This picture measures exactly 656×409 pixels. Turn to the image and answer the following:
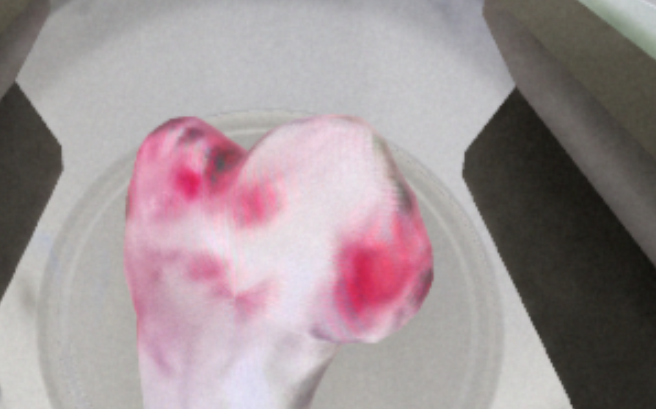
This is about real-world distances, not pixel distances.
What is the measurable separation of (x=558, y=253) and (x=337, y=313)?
54 millimetres

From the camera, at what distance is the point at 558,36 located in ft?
0.262

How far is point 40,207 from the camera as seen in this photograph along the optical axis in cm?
9.1

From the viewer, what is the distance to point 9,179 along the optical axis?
85 millimetres

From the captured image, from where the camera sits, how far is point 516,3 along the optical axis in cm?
9.0

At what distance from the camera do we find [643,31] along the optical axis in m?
0.079

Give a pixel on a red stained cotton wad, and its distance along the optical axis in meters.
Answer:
[337, 260], 0.131 meters

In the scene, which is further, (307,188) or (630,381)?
(307,188)

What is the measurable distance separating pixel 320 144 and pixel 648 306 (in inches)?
3.06

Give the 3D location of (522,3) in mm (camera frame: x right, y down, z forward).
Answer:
(18, -19, 90)

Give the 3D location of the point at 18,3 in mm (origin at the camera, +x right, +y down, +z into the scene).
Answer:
(-29, -19, 85)

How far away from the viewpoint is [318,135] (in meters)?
0.139

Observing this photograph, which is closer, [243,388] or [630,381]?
[630,381]

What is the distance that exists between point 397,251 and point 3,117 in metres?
0.064

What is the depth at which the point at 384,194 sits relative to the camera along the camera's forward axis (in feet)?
0.451

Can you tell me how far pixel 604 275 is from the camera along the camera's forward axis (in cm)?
7.1
